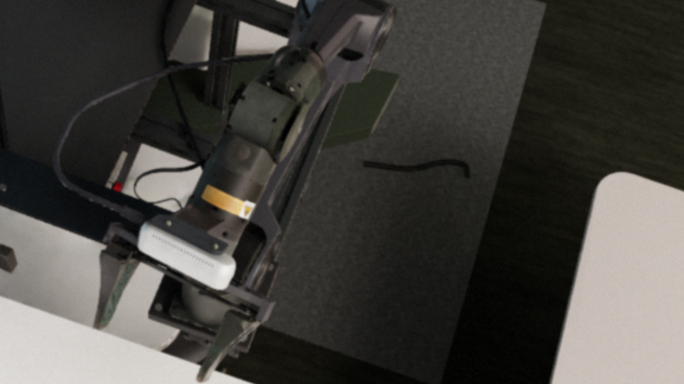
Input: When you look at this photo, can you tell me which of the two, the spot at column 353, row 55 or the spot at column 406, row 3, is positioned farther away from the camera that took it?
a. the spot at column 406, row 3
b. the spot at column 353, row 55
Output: a.
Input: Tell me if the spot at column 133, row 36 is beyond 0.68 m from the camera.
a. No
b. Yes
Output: b.
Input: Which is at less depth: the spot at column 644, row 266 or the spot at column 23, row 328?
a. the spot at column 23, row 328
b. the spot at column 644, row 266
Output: a.
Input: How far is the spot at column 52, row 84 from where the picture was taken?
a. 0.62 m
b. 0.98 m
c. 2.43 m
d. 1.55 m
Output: d.
